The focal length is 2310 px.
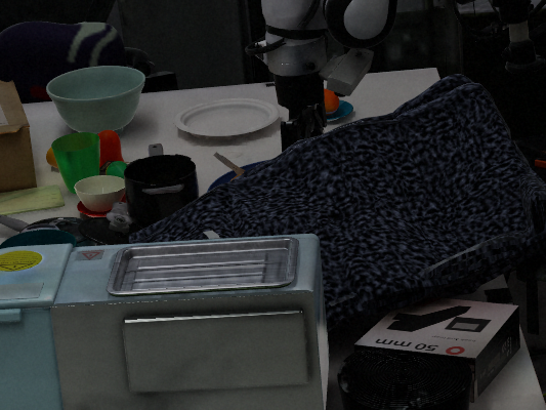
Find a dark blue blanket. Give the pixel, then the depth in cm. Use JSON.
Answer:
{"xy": [372, 211], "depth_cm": 313.9}

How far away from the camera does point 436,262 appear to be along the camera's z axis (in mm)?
3057

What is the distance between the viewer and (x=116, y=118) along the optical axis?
12.621ft

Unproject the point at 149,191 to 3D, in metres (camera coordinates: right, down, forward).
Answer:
(-0.185, -0.021, 3.445)

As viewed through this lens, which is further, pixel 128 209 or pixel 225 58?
pixel 225 58

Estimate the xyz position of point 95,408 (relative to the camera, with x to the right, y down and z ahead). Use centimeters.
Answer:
(-21.8, 25.0, 284.1)

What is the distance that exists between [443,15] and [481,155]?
223.9 centimetres

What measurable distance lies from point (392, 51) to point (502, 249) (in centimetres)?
242.6

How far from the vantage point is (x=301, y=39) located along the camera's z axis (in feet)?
11.137

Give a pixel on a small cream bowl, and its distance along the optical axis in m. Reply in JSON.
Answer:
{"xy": [89, 189], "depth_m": 3.611}

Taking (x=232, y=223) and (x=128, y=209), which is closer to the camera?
(x=232, y=223)

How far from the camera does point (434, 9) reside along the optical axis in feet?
17.650

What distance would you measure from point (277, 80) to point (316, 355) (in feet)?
2.461

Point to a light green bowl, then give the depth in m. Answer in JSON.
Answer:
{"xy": [102, 104], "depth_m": 3.816}

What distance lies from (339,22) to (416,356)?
61.1cm

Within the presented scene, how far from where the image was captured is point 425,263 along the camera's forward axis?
304.9 centimetres

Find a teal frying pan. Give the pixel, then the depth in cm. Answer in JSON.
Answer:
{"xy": [2, 220], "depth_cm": 352.4}

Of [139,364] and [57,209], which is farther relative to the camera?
[57,209]

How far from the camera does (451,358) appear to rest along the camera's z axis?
9.516 feet

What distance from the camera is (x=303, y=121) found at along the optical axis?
3.459 meters

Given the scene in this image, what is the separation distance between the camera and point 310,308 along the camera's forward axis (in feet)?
9.101
